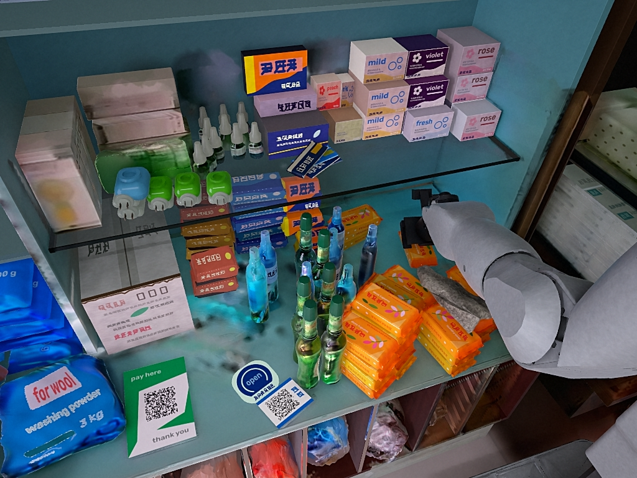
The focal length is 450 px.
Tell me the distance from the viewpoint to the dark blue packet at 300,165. About 949 millimetres
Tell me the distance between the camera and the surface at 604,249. About 1055 millimetres
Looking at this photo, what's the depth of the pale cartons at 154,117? About 842 millimetres
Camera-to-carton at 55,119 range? About 761 millimetres
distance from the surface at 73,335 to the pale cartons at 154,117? About 479 millimetres
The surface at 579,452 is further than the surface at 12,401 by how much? About 365 millimetres
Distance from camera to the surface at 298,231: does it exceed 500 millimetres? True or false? True
